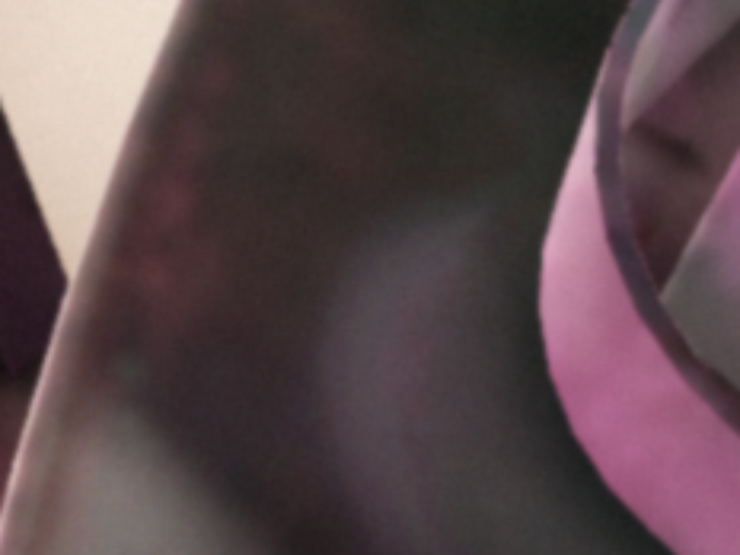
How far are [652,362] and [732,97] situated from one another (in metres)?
0.055

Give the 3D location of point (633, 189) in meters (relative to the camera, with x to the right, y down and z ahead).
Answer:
(0.029, -0.010, 0.175)

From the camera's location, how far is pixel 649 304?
0.134 m

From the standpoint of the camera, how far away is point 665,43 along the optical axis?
0.163 meters

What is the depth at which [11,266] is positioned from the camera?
2.595ft

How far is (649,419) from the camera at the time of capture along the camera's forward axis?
0.470ft

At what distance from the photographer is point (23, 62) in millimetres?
963

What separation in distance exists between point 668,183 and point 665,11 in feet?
0.094

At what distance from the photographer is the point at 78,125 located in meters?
0.946

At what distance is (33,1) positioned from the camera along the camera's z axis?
3.218 feet

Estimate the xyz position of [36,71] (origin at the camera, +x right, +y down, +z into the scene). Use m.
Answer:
(-0.196, -0.121, 0.960)

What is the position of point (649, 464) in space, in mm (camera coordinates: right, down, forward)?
(26, 18, 150)

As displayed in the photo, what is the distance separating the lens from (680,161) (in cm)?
17.7

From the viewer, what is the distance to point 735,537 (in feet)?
0.478
